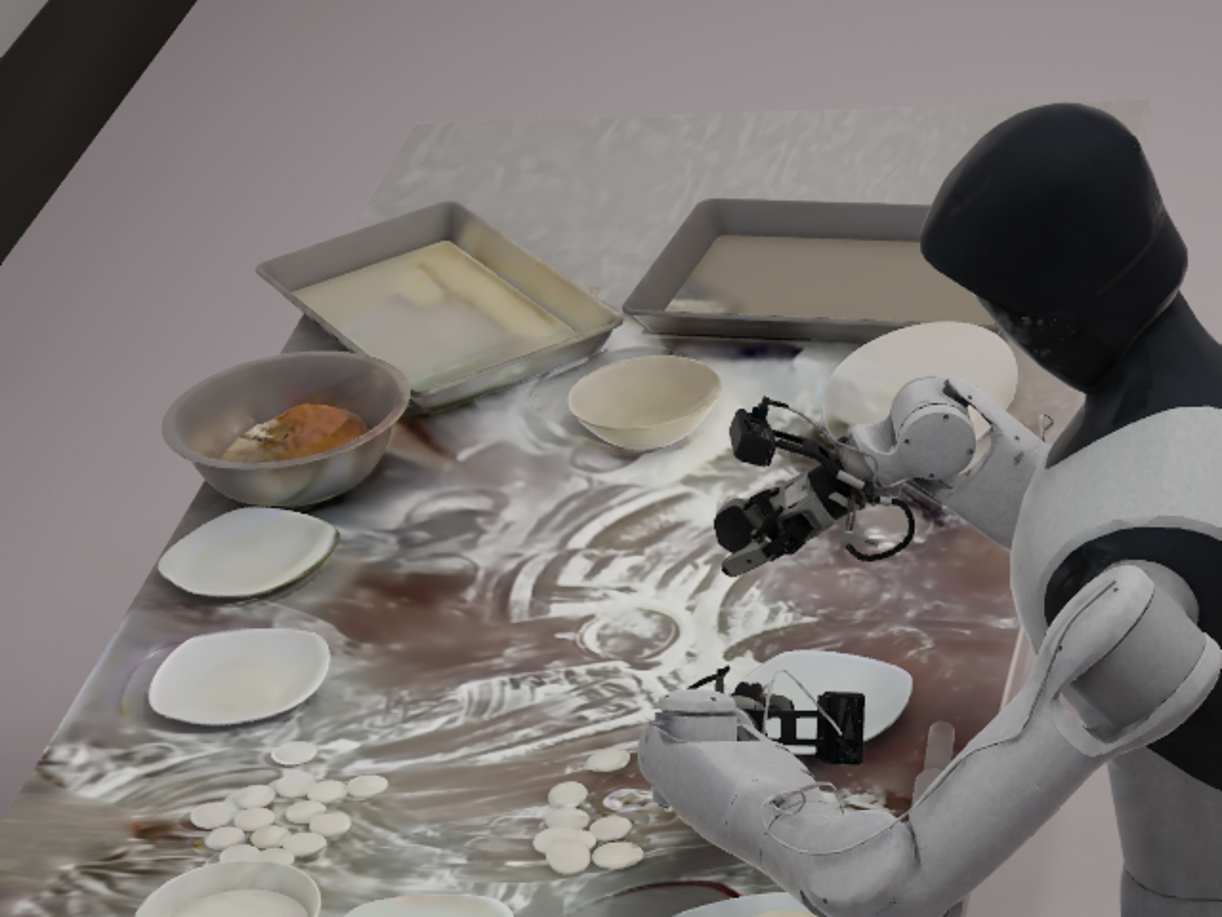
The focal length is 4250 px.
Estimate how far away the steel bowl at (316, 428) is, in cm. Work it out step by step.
Real size ≈ 27.3 cm
Edges: (162, 428), (392, 428)
Apparent size = 392 − 162 = 230 px
Depth = focal length × real size ÷ apparent size = 4250 × 27.3 ÷ 230 = 504.5 cm
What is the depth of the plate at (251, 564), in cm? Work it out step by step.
Real size ≈ 20.2 cm
Edges: (158, 565), (339, 539)
Apparent size = √((339 − 158)² + (565 − 539)²) = 183 px
Depth = focal length × real size ÷ apparent size = 4250 × 20.2 ÷ 183 = 469.1 cm
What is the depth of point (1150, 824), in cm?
382.8
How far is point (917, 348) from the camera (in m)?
4.810
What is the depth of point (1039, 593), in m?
3.708
